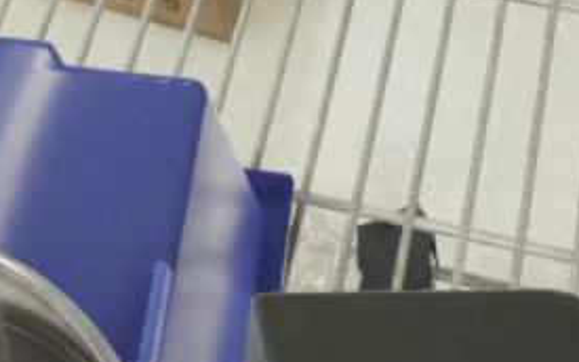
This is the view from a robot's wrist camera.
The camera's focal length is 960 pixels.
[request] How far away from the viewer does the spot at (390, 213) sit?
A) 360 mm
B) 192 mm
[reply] A
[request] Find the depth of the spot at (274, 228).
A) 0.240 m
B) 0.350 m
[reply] B
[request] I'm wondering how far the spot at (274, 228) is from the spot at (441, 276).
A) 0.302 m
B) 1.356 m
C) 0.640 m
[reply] C
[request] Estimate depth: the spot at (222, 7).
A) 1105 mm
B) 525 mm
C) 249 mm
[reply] A
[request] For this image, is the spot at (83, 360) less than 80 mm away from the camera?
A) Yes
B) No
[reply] B
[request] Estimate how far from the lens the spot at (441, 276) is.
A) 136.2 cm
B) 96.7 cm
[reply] B
